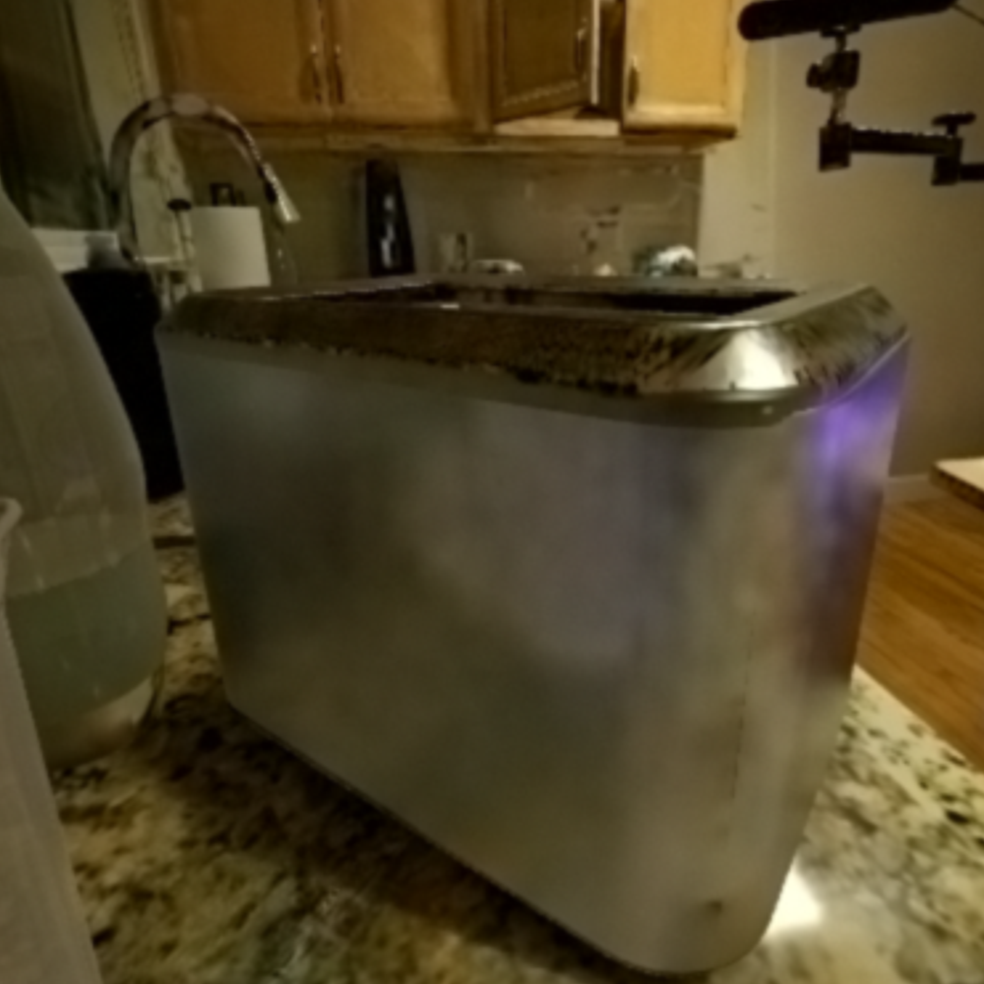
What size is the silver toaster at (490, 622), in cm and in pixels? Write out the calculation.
Physical span ≈ 25.0 cm
Endpoints: (209, 617), (858, 629)
Apparent span = √((858 − 209)² + (629 − 617)²) = 649 px
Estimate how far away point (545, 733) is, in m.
0.184
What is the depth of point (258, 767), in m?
0.289
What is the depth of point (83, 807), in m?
0.270
